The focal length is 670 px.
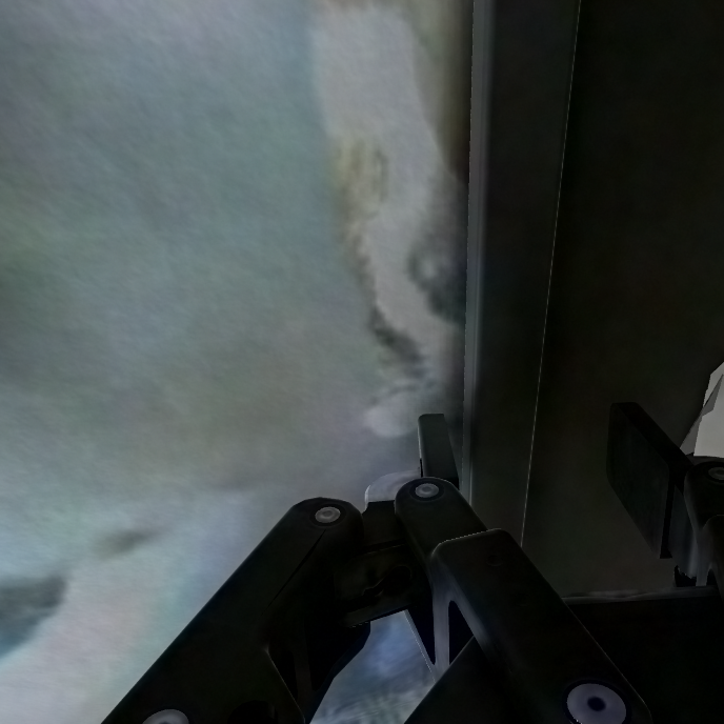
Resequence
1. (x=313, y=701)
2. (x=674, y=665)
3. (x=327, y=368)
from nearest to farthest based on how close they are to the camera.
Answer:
(x=674, y=665) → (x=313, y=701) → (x=327, y=368)

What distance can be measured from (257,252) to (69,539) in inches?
3.19

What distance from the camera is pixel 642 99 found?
0.440 ft

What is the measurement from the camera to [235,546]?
0.569 feet

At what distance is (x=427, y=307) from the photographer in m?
0.151

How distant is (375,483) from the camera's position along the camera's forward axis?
137 mm

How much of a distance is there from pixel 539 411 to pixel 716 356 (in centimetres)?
5.4

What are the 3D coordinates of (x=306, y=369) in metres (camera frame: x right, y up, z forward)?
(-0.012, -0.002, 0.152)

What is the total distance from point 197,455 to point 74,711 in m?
0.097

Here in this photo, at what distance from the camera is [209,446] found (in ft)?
0.507

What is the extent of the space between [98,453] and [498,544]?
0.092 metres

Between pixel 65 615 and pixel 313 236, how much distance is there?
11.4 centimetres

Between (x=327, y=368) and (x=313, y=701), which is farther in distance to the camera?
(x=327, y=368)

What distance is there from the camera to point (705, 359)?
0.182 meters

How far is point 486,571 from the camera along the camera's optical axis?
9.0cm

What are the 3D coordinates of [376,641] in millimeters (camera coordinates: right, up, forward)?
(6, -99, 233)

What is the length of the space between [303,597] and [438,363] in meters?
0.073

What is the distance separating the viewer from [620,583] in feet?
0.785

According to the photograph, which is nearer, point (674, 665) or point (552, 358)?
point (674, 665)

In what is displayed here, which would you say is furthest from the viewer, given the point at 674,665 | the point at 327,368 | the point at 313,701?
the point at 327,368

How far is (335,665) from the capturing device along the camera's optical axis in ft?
0.377

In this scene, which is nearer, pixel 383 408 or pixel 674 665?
pixel 674 665

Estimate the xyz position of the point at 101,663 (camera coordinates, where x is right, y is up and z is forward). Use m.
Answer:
(-0.068, -0.080, 0.181)
